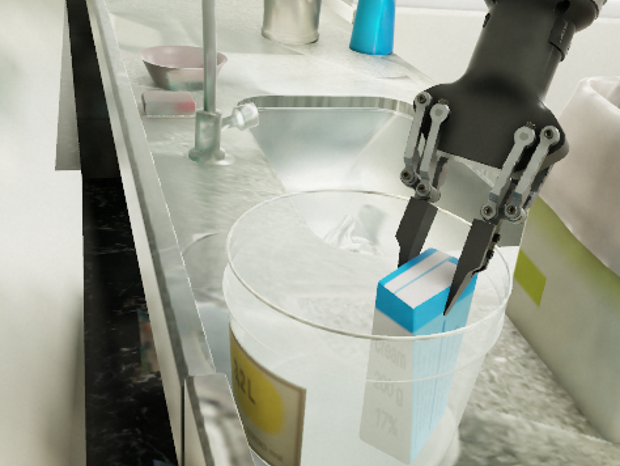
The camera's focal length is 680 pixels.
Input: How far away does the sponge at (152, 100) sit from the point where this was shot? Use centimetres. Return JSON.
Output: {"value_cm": 99.7}
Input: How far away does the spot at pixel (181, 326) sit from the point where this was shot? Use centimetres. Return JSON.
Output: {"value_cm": 44.8}
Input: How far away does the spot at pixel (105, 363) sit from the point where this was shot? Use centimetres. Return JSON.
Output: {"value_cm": 179.8}
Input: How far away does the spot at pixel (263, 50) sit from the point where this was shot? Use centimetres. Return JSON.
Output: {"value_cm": 139.5}
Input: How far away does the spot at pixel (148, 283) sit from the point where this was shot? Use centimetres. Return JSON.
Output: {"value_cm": 56.2}
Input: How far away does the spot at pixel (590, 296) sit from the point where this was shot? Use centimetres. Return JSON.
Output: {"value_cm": 49.4}
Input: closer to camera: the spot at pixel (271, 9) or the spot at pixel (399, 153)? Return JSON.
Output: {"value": "spot at pixel (399, 153)"}
